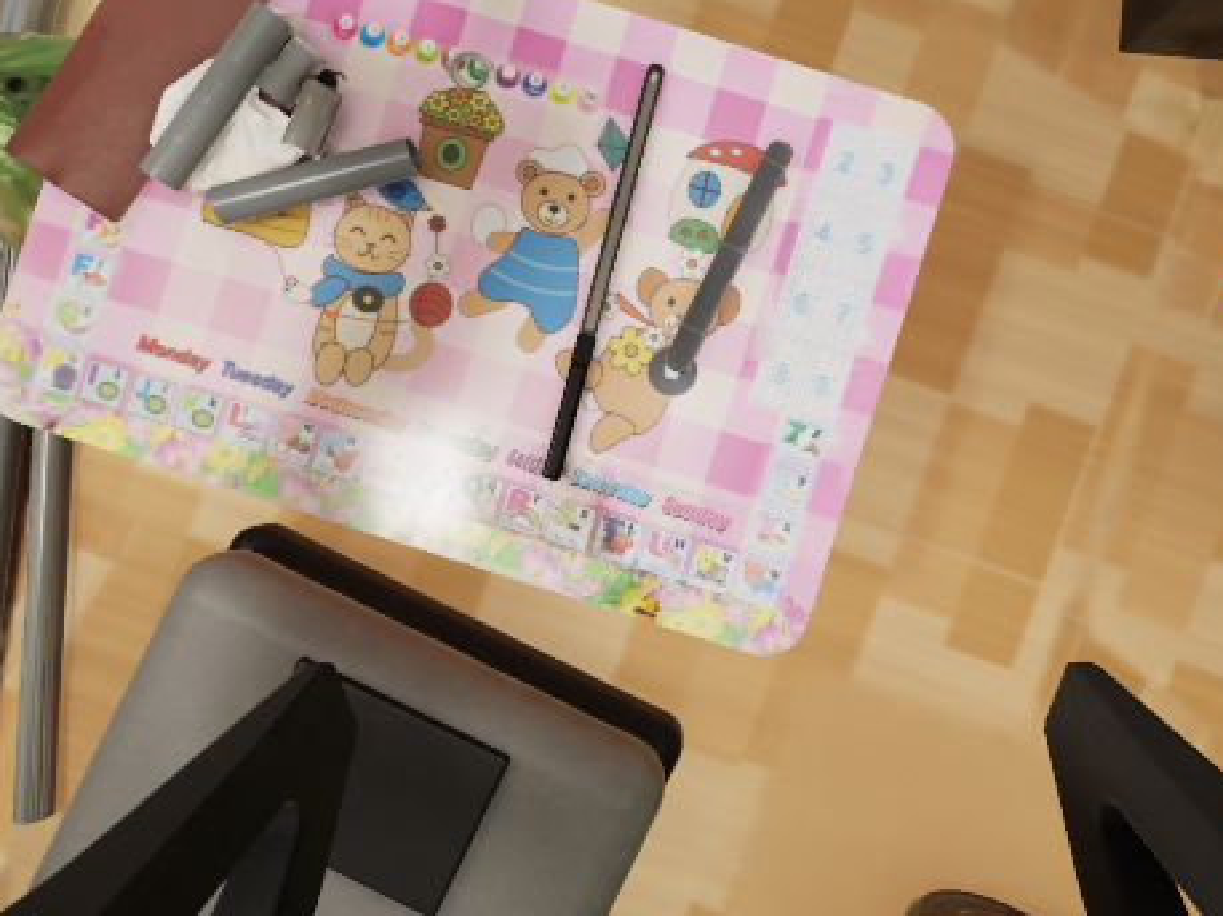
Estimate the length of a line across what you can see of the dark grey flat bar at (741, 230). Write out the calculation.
Physical size ≈ 18.2 cm
Opposite edges: (673, 370), (785, 141)
Apparent size = √((785 - 673)² + (370 - 141)²) = 255 px
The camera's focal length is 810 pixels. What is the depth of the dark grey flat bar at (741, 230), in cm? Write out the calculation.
Distance = focal length · physical size / apparent size = 810 · 18.2 / 255 = 57.8 cm
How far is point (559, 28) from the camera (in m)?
0.582
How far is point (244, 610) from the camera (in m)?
0.693
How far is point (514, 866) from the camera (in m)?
0.686
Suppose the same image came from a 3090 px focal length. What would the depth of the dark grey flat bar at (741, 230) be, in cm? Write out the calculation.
Distance = focal length · physical size / apparent size = 3090 · 18.2 / 255 = 220.5 cm
